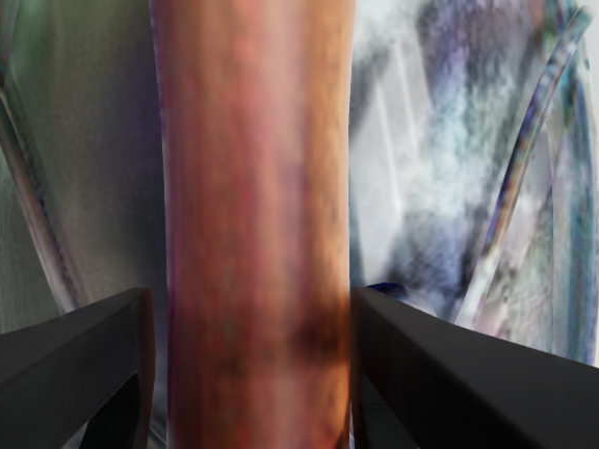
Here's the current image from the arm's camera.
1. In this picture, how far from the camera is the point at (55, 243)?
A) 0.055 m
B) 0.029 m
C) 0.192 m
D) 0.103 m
C
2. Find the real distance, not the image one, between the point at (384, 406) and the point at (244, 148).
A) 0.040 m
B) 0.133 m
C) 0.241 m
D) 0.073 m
A
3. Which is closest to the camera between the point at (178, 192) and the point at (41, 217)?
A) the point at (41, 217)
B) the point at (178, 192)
B
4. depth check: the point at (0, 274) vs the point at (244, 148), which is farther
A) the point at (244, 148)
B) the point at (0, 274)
B
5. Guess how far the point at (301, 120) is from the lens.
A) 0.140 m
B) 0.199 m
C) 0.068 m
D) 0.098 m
D
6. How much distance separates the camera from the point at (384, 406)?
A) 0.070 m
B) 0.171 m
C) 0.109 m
C
